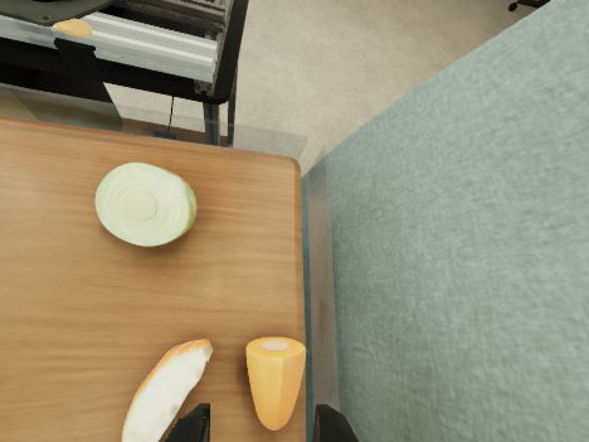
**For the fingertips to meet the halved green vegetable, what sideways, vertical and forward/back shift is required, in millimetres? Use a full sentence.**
The move that takes the tool tip to the halved green vegetable, in its own frame, is 80 millimetres to the left, 93 millimetres up and 48 millimetres forward.

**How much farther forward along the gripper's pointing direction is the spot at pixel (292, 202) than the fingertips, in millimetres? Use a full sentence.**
The approach depth from the fingertips to the spot at pixel (292, 202) is about 109 millimetres.

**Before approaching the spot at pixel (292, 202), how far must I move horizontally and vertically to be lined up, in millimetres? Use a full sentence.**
Aligning the claw with the spot at pixel (292, 202) in the end effector's frame takes 18 millimetres to the right and 95 millimetres up.

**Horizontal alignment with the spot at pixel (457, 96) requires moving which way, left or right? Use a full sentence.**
To center on the spot at pixel (457, 96), the arm must translate right.

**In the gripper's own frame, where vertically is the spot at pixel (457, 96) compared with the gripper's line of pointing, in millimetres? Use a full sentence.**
Seen from the wrist camera, the spot at pixel (457, 96) sits off the gripper axis vertically, at 178 millimetres up.

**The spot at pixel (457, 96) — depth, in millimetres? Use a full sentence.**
The photo places the spot at pixel (457, 96) at a depth of 193 millimetres.

